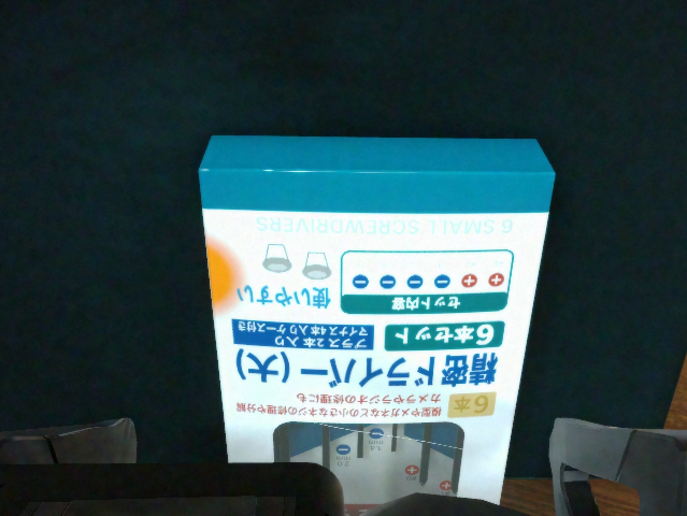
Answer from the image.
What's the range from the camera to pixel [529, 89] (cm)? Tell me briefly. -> Approximately 17.0 cm.
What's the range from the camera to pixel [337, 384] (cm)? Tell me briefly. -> Approximately 18.8 cm.
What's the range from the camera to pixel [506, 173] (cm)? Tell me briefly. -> Approximately 16.1 cm.
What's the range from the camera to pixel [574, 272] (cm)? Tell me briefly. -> Approximately 19.6 cm.
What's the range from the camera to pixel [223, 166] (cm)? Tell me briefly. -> Approximately 16.2 cm.
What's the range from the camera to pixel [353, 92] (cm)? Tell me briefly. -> Approximately 17.1 cm.
